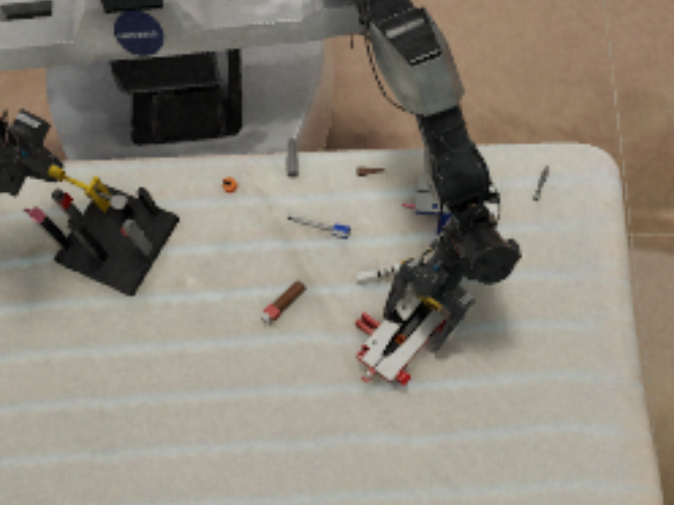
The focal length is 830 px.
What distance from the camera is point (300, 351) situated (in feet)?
3.988

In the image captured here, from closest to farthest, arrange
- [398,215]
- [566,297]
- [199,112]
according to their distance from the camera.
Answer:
[566,297]
[398,215]
[199,112]

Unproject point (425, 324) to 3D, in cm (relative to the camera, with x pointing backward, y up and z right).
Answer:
(-119.7, -10.5, 12.9)

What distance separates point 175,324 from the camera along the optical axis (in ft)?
4.131

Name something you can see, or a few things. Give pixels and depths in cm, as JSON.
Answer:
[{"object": "black square stand", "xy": [123, 253], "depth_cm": 129.8}]

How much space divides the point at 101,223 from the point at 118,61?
327 millimetres

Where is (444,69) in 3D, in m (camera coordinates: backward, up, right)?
(-1.015, 0.217, 0.130)

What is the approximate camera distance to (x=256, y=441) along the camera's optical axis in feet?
3.829

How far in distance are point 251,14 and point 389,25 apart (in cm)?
40.1

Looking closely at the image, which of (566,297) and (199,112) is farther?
(199,112)

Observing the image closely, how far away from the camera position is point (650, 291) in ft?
5.403

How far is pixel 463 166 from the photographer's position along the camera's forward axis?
1.054 meters

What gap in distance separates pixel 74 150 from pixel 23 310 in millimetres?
434

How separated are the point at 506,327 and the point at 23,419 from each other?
71.5cm

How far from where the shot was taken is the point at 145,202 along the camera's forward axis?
1.281 metres

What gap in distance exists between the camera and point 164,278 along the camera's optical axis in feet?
4.243

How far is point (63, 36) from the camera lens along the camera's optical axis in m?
1.421
